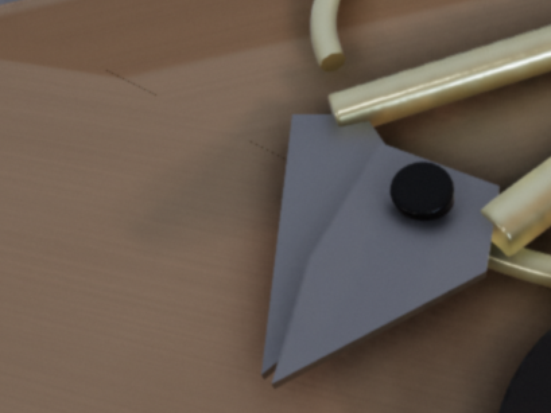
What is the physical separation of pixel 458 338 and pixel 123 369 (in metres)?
0.055

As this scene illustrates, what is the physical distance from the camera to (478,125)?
16.1 cm

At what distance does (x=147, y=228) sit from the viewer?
0.538ft

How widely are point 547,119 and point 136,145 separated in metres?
0.076

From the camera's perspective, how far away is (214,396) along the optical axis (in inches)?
5.74

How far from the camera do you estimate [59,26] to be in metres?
0.193

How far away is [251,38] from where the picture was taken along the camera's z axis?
18.2 cm

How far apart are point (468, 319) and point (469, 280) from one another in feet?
0.046

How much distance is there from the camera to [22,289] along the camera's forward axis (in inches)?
6.41

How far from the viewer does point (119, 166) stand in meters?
0.172

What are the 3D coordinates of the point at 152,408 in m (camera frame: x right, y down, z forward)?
(-0.019, 0.032, 0.147)

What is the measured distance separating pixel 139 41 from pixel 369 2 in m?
0.048

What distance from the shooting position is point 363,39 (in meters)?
0.176

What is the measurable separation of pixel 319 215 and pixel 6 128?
0.073 meters

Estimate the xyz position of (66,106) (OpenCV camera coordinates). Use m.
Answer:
(-0.041, -0.020, 0.182)

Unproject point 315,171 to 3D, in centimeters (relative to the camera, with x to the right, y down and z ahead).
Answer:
(0.7, -0.6, 15.2)

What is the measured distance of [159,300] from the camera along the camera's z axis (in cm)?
15.6
